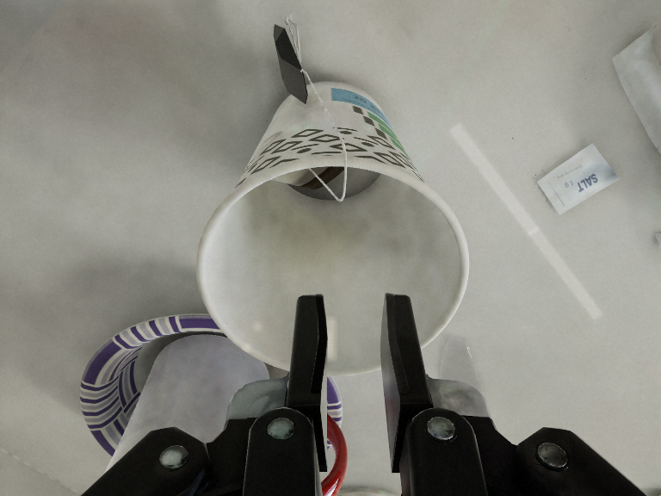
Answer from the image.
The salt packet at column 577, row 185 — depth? roughly 29.9 cm
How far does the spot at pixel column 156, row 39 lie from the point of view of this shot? roughly 26.2 cm
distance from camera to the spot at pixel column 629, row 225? roughly 31.6 cm
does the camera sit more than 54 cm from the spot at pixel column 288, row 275 no
